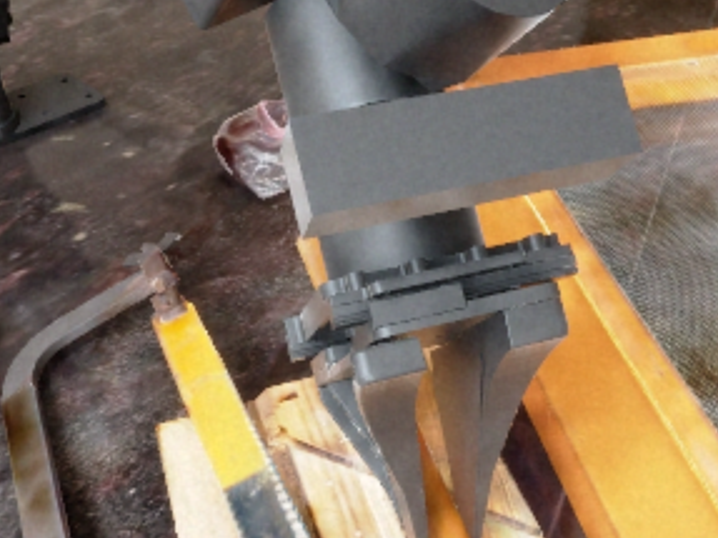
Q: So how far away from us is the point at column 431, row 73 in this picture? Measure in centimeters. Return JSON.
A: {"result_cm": 29.3}
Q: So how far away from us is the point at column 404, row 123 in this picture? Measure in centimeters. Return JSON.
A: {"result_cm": 23.4}
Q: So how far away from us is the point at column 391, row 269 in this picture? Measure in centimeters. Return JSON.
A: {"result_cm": 29.1}
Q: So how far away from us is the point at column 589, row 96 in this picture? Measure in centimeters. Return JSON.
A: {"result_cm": 24.4}
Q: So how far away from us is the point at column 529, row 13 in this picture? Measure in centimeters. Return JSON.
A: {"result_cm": 25.6}
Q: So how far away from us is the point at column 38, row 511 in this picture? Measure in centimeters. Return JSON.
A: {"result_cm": 44.8}
